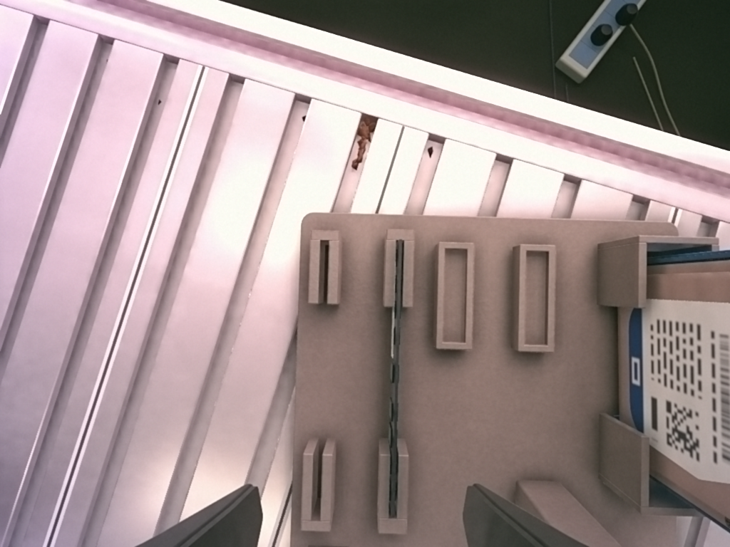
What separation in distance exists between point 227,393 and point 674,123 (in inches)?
47.84

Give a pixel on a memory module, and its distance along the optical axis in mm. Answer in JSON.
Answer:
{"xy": [393, 422], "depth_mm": 219}

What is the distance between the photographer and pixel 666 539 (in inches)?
9.39

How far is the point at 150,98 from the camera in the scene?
25.8 cm

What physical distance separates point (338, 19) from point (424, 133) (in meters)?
0.980

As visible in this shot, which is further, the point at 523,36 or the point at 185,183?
the point at 523,36

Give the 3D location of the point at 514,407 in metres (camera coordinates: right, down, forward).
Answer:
(0.081, 0.073, 0.242)

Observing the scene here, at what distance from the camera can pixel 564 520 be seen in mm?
199

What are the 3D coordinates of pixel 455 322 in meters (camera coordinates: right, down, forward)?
(0.048, 0.026, 0.236)

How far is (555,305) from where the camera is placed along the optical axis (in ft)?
0.799

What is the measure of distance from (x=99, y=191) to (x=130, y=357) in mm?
97

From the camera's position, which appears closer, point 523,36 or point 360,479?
point 360,479

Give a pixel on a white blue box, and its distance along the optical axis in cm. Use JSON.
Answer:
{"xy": [579, 50], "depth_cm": 102.0}

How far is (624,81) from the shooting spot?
41.49 inches

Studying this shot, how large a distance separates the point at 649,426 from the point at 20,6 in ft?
1.340

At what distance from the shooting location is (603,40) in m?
0.993

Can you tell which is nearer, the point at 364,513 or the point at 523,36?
the point at 364,513

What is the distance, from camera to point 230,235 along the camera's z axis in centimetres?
25.3

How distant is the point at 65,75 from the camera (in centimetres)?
25.7
